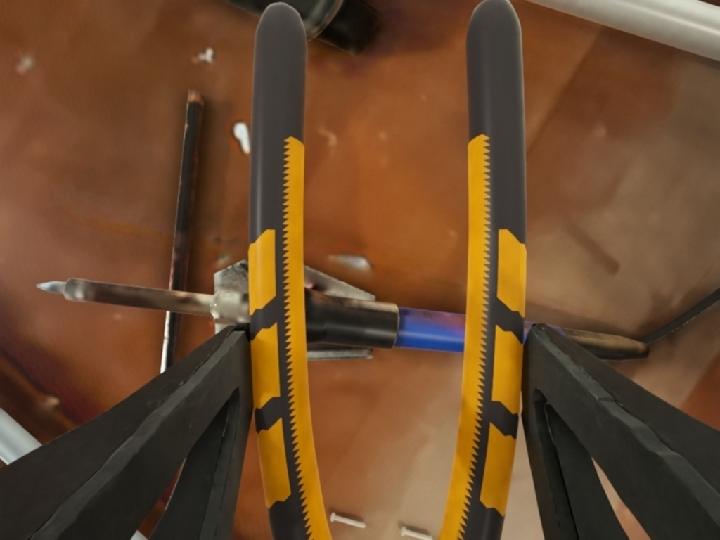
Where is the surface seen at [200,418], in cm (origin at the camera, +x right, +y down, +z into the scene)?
(-2.6, 2.4, 7.1)

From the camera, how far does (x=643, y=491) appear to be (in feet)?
0.17

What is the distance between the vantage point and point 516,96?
0.09 metres

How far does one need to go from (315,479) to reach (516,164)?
81 millimetres

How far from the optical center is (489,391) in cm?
8.9

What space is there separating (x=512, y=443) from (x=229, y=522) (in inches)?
2.30

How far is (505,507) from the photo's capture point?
0.09 metres

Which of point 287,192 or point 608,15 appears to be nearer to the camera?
point 287,192

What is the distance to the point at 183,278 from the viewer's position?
194 mm

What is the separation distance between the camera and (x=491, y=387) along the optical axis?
0.09 metres

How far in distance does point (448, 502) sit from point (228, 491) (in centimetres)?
4.7

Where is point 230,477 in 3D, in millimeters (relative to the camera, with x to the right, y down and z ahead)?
(-25, 40, 85)

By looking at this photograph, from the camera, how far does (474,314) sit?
94 millimetres

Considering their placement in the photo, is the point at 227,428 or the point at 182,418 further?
the point at 227,428

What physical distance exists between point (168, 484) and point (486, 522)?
6.2 cm

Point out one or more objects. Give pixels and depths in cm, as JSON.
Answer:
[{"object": "black cord", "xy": [700, 305], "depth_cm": 19.4}, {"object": "dark thin stick", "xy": [195, 131], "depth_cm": 19.6}]

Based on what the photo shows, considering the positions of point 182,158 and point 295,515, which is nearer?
point 295,515

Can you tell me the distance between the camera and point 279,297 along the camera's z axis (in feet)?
0.30
